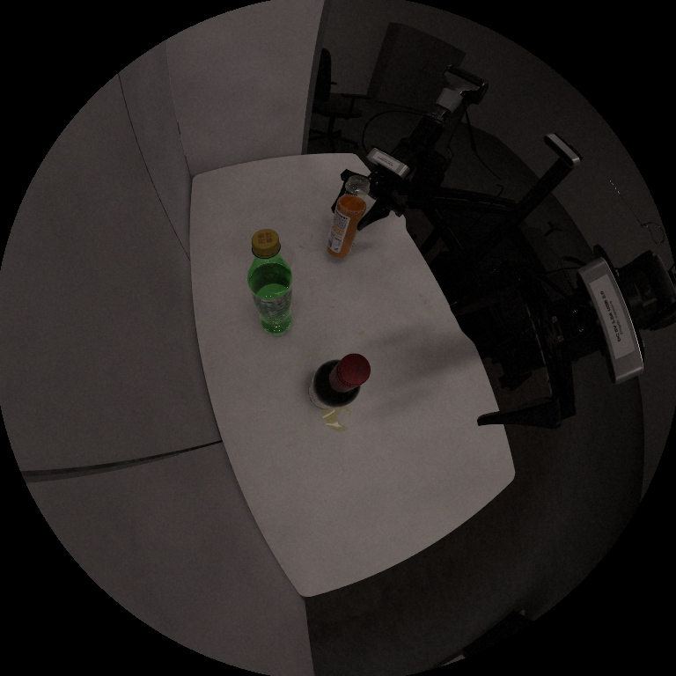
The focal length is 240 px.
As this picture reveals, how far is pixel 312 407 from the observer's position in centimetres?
41.8

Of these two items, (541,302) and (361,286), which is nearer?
(541,302)

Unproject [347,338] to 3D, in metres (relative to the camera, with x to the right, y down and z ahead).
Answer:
(0.018, 0.001, 0.472)

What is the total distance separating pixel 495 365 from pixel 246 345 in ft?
5.37

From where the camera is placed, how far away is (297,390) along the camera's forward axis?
0.42m

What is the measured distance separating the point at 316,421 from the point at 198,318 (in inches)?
12.34

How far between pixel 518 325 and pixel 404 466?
560mm

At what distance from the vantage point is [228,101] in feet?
1.25

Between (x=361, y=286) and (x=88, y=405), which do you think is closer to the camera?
(x=88, y=405)

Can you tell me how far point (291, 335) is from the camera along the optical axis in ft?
1.49

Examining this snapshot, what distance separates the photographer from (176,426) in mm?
226

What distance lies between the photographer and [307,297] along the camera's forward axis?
1.593 ft

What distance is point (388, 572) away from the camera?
2.858 ft

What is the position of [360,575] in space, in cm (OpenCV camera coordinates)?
(4.6, 48.9, 31.3)

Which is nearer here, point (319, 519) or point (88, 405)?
point (88, 405)

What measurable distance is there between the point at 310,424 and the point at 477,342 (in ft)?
3.60

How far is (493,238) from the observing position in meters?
0.50
